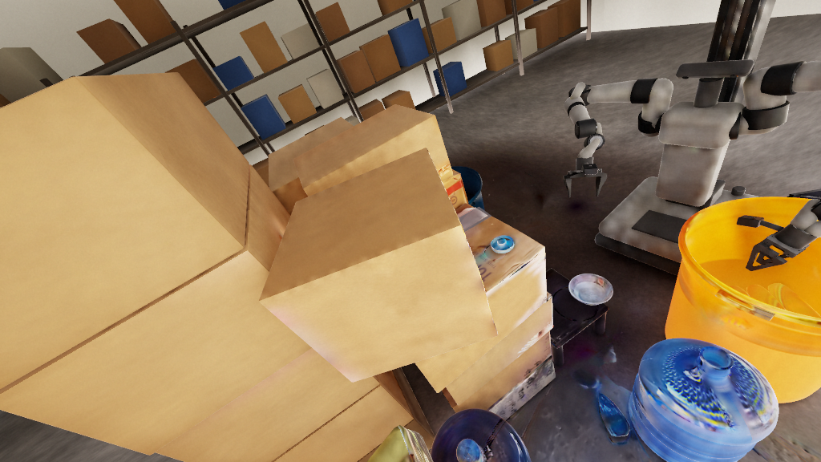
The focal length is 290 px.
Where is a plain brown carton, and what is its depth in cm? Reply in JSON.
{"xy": [394, 228], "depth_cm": 45.2}
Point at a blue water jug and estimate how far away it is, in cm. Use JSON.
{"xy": [701, 384], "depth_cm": 71.7}
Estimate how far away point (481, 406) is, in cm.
98.8
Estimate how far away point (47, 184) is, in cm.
35.4
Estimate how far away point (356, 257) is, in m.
0.43
